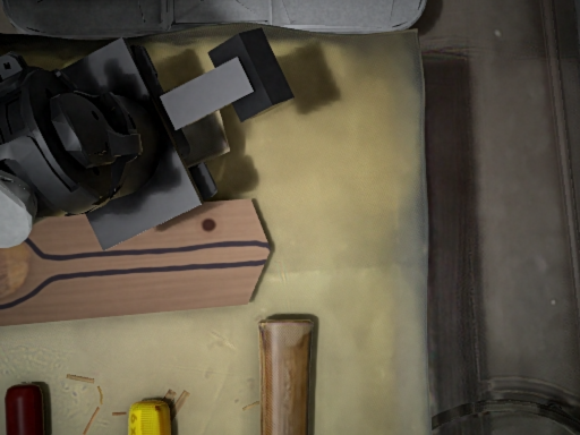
Query: In this picture, how far from the camera is the red handled screwdriver seen at x=18, y=417?
Result: about 0.64 m
Query: Please report the distance between the lens and the spot at x=462, y=23.
Result: about 1.44 m
Query: Kindly provide the distance between the spot at x=466, y=401 and the red handled screwdriver seen at x=18, y=417.
Result: about 0.91 m
Query: What is the depth value of the spot at x=571, y=214?
Result: about 1.44 m
Query: Please identify which of the spot at x=520, y=24 and the spot at x=236, y=171 is nearest the camera.
Result: the spot at x=236, y=171
